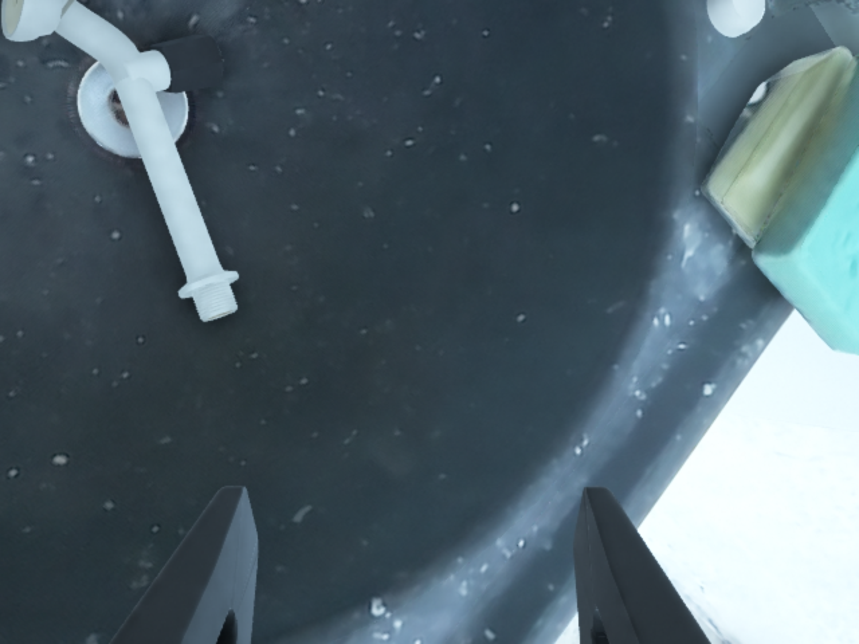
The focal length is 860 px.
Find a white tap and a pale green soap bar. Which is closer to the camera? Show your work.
White tap: pixel (167, 58), depth ≈ 46.4 cm
Pale green soap bar: pixel (804, 85), depth ≈ 36.6 cm
Depths: 36.6 < 46.4
Answer: pale green soap bar
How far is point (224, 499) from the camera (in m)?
0.11
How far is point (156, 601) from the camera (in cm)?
9.1
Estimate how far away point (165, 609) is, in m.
0.09
